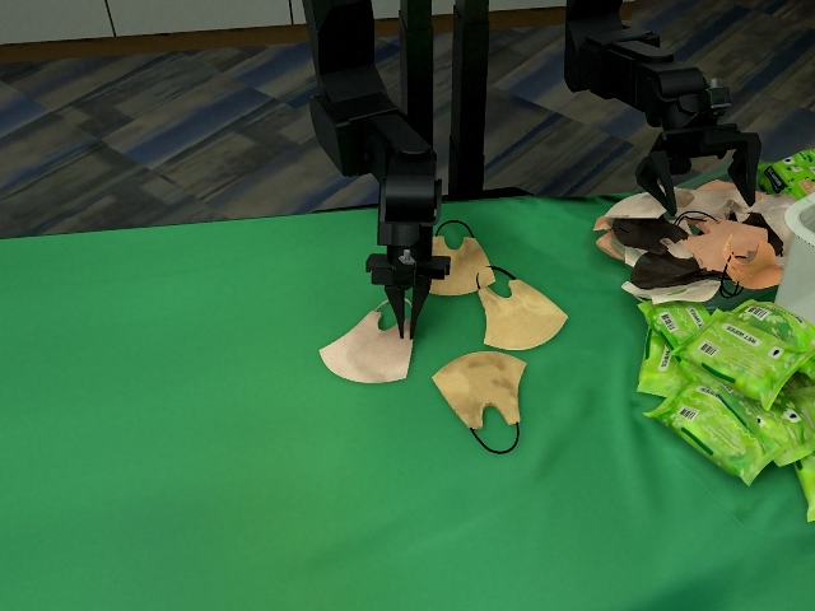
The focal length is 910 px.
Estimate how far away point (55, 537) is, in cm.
97.0
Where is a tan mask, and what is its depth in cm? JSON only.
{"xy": [479, 381], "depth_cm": 110.2}
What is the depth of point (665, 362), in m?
1.100
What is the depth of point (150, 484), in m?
1.015
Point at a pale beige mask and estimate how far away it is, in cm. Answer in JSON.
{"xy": [380, 348], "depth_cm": 114.2}
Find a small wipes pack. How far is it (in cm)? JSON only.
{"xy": [745, 355], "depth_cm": 103.6}
